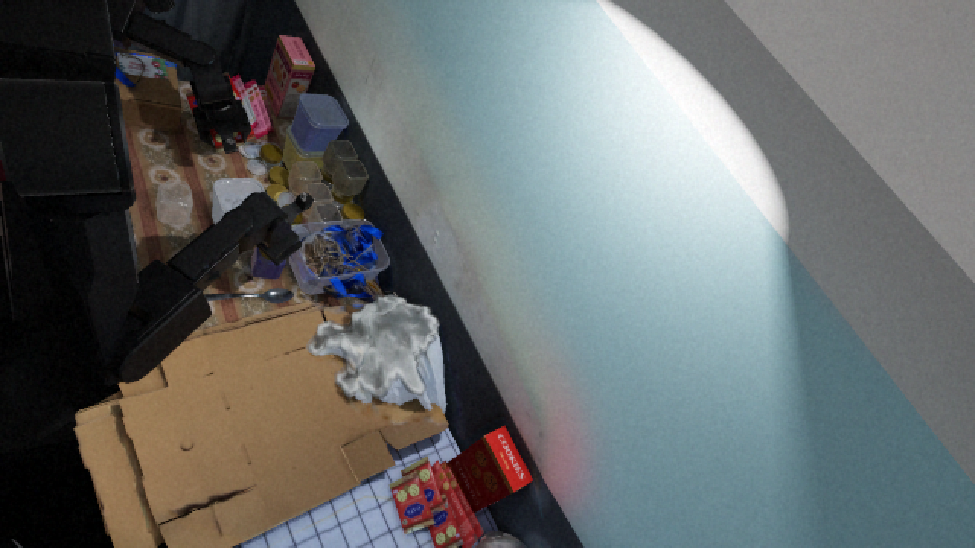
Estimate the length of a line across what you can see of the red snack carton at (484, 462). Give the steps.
True span ≈ 11.8 cm
Edge pixels: (474, 442), (503, 497)
Span in the image = sqrt((503 - 474)^2 + (497 - 442)^2) = 62 px
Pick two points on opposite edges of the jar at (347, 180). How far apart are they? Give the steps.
True span ≈ 9.4 cm
Edge pixels: (341, 194), (358, 160)
Span in the image = sqrt((358 - 341)^2 + (194 - 160)^2) = 38 px
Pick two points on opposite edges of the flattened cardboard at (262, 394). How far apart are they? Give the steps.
True span ≈ 38.3 cm
Edge pixels: (231, 331), (317, 505)
Span in the image = sqrt((317 - 231)^2 + (505 - 331)^2) = 194 px
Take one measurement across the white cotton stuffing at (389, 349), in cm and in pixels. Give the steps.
True span ≈ 29.2 cm
Edge pixels: (309, 339), (443, 357)
Span in the image = sqrt((443 - 309)^2 + (357 - 339)^2) = 135 px
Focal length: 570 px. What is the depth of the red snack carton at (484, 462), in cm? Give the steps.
Distance = focal length * true span / span in the image = 570 * 11.8 / 62 = 108.5 cm
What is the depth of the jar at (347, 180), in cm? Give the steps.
Distance = focal length * true span / span in the image = 570 * 9.4 / 38 = 141.0 cm
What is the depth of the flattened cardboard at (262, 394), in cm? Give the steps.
Distance = focal length * true span / span in the image = 570 * 38.3 / 194 = 112.5 cm
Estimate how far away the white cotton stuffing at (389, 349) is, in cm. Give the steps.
Distance = focal length * true span / span in the image = 570 * 29.2 / 135 = 123.3 cm
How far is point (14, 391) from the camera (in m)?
1.03
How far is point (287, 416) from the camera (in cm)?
113.0
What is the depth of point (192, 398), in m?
1.06
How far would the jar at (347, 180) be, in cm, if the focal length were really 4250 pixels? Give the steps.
Distance = focal length * true span / span in the image = 4250 * 9.4 / 38 = 1051.3 cm
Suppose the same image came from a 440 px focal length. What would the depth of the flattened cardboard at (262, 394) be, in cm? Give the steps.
Distance = focal length * true span / span in the image = 440 * 38.3 / 194 = 86.9 cm
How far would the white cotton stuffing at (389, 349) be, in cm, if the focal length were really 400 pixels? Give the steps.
Distance = focal length * true span / span in the image = 400 * 29.2 / 135 = 86.5 cm
